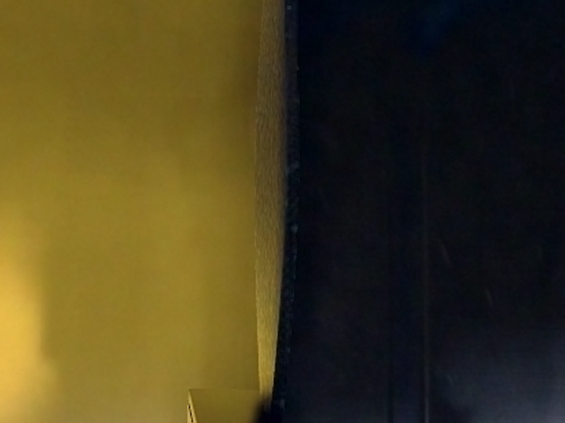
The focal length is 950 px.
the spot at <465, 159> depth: 176 mm
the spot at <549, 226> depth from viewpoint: 181 mm
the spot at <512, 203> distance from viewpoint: 179 mm
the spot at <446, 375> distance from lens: 178 mm
